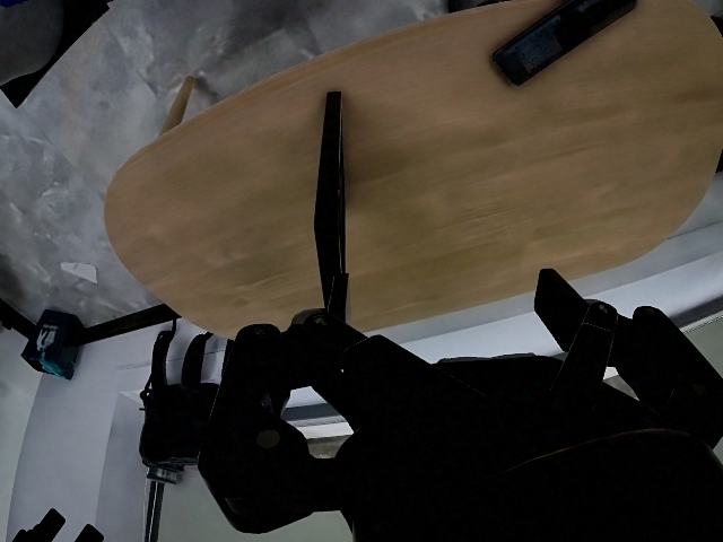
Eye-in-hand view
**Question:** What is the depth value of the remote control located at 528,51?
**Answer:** 295 millimetres

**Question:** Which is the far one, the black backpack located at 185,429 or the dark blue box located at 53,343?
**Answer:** the dark blue box

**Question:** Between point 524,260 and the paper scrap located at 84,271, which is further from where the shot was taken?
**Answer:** the paper scrap located at 84,271

